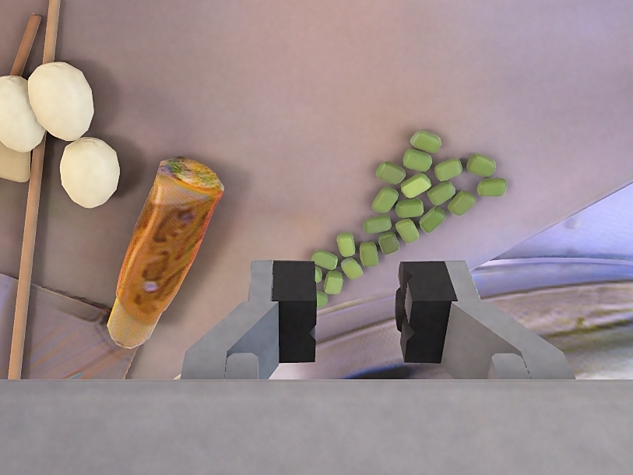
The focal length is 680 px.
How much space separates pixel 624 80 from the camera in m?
0.279

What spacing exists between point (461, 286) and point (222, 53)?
0.524 ft

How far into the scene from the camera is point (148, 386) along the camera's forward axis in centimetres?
10.9

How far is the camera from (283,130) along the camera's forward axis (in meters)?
0.286

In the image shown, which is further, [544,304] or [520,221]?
[544,304]

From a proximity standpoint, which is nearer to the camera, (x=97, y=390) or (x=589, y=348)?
(x=97, y=390)

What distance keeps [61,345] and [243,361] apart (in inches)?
10.09

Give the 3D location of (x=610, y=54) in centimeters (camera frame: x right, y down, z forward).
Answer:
(11.5, -7.1, 27.3)

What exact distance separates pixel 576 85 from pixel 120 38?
18.2 cm

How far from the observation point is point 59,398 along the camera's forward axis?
10.5 centimetres

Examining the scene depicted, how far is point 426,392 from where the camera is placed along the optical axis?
0.358 ft

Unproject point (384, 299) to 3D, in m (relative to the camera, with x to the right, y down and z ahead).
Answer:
(0.033, 0.031, 0.339)

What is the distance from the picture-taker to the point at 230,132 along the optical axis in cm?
28.6

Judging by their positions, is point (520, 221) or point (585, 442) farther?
point (520, 221)

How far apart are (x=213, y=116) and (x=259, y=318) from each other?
163mm

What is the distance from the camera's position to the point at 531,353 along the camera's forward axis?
12.8cm

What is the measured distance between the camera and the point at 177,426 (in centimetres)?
10.1
